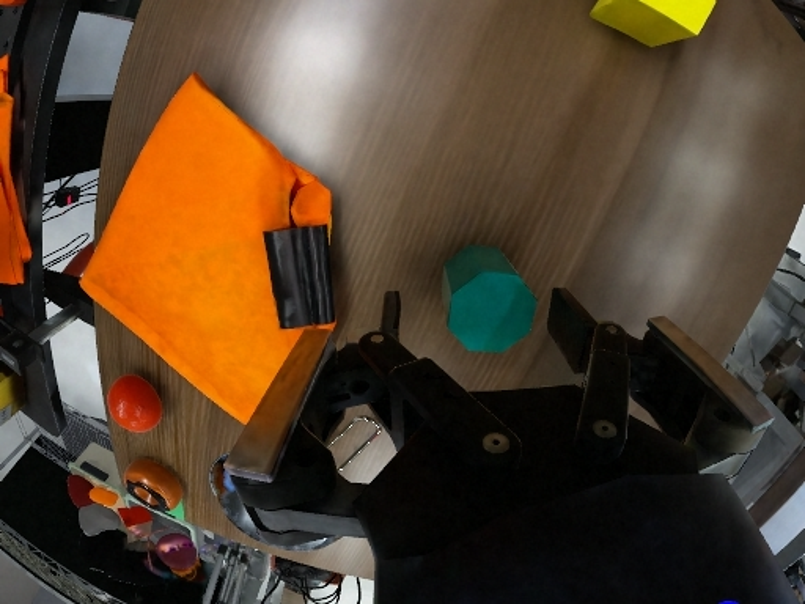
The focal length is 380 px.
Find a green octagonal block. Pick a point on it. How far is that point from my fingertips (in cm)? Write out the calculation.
Where the fingertips would meet: at (475, 301), depth ~ 17.0 cm
Green octagonal block: at (485, 310), depth ~ 15.6 cm
Forward = object depth - fingertip depth = 15.6 - 17.0 = -1.4 cm
Right of the fingertips ~ 0.1 cm
Down from the fingertips ~ 0.4 cm
Total distance = sqrt(forward**2 + right**2 + down**2) = sqrt((-1.4)**2 + 0.1**2 + 0.4**2) = 1.5 cm
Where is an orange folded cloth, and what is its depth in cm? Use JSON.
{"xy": [230, 304], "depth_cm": 18.1}
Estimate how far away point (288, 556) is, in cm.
32.6
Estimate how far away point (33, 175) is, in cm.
16.5
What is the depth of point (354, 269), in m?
0.19
